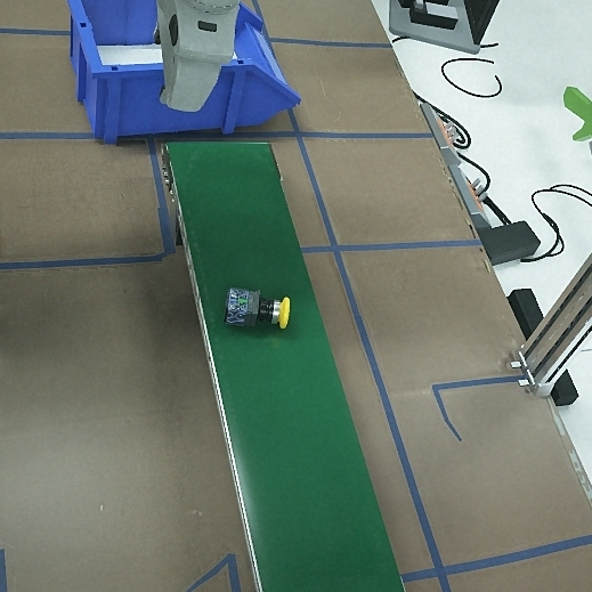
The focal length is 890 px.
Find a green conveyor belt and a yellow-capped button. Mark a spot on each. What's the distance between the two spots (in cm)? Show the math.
Green conveyor belt: pixel (288, 387), depth ≈ 107.1 cm
Yellow-capped button: pixel (240, 305), depth ≈ 108.6 cm
Difference in the image plane ≈ 11.5 cm
Depth difference = 108.6 - 107.1 = 1.5 cm
Total distance = √(difference in the image plane² + depth difference²) = √(11.5² + 1.5²) = 11.6 cm
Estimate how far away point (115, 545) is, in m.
0.971
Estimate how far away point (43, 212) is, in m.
1.227
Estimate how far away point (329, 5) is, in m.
1.708
